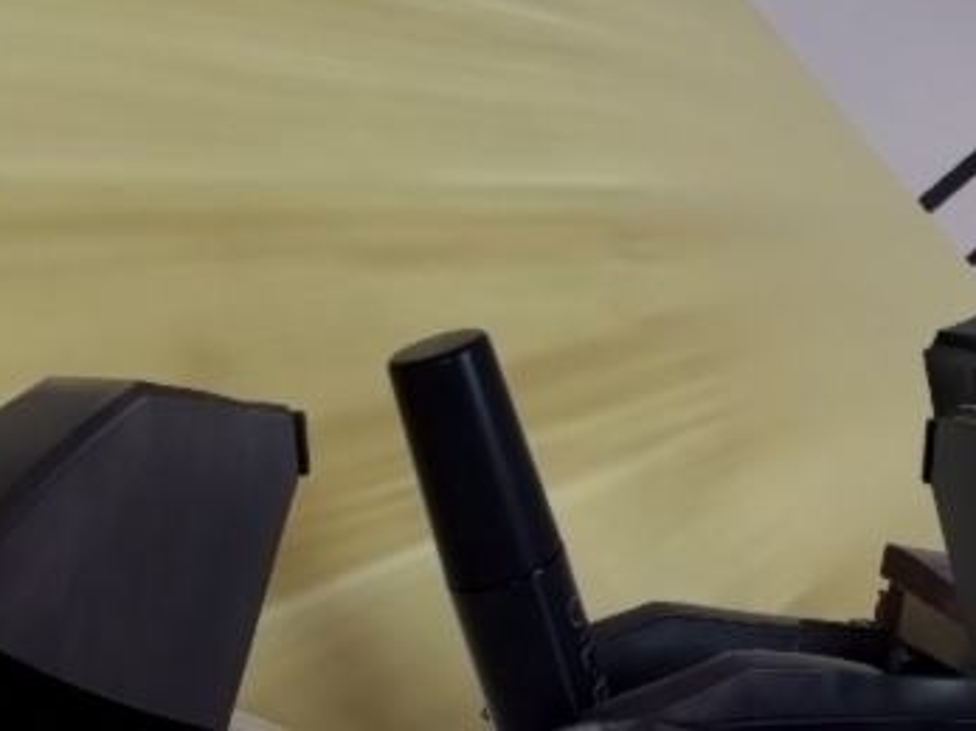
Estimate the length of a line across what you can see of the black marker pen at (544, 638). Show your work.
True size ≈ 1.6 cm
Endpoints: (470, 662), (590, 624)
Size in pixels = √((590 - 470)² + (662 - 624)²) = 126 px
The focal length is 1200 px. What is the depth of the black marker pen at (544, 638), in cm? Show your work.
Distance from the camera = focal length · true size / size in pixels = 1200 · 1.6 / 126 = 15.2 cm
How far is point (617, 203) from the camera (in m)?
0.618
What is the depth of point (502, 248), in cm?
49.9
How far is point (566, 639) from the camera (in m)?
0.157
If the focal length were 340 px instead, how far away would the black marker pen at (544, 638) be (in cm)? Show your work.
Distance from the camera = focal length · true size / size in pixels = 340 · 1.6 / 126 = 4.3 cm
